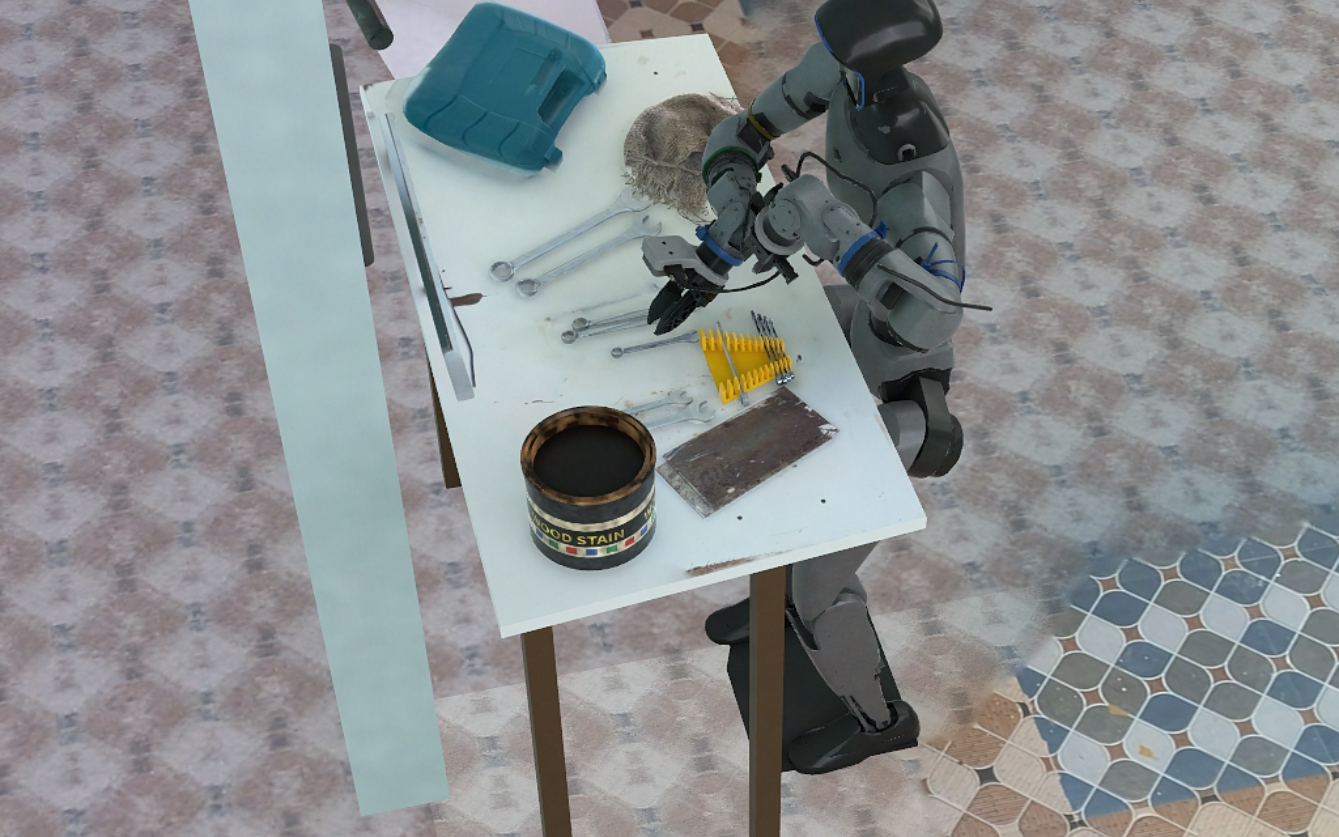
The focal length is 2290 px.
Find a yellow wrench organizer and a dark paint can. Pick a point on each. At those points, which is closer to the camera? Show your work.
Yellow wrench organizer: pixel (752, 355), depth ≈ 287.4 cm
Dark paint can: pixel (594, 510), depth ≈ 255.8 cm
Comparison: 255.8 < 287.4
Closer: dark paint can
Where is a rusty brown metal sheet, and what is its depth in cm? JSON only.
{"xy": [789, 427], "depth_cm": 278.1}
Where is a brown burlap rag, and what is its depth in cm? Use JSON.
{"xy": [667, 153], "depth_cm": 311.4}
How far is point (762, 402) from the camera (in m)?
2.811
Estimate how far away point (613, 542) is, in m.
2.604
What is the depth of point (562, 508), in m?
2.562
